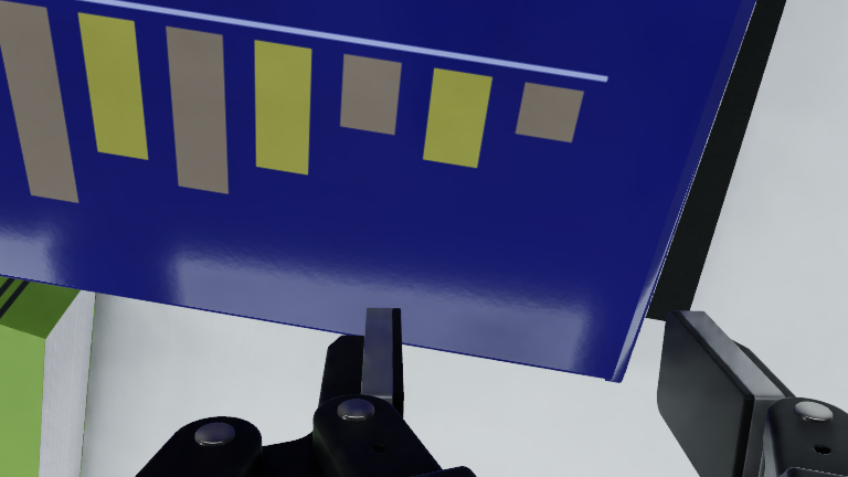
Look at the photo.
To line the hand up with pixel <627, 456>, how far left or right, and how far up or down? Report lengths in inches. A rough figure will do. Spell it out. three inches to the right / five inches down
To line the hand up with pixel <18, 251>, how far left or right, and how far up or down? Report lengths in inches. A rough figure will do. Spell it out. five inches to the left / zero inches up
Is pixel <415, 285> within 0.38 inches of the gripper's line of approach? no
Would the gripper still be short of pixel <18, 251> after advancing 4 inches in the direction it points? no
